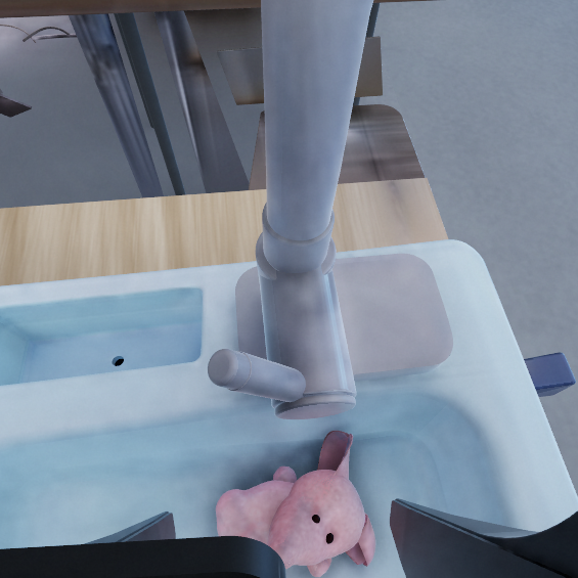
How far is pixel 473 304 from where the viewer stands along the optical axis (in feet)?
0.625

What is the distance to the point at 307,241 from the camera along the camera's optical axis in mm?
121

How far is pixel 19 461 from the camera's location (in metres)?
0.175

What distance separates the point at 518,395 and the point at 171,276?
0.157 meters

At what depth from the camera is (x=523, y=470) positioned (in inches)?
6.31

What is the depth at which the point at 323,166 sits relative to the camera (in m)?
0.094

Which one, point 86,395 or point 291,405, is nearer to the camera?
point 291,405

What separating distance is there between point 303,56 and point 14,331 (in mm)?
198

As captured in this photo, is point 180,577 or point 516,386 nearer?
point 180,577

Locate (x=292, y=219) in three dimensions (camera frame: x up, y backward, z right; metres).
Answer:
(0.019, -0.112, 0.001)

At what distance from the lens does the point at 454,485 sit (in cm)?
19.0

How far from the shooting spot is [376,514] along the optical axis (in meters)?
0.201

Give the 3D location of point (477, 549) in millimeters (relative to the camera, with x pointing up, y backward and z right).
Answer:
(-54, -88, 39)

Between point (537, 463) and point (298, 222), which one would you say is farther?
point (537, 463)

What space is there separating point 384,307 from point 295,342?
0.212 feet

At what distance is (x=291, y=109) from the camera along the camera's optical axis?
0.081 m

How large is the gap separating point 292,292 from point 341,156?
4.9 centimetres

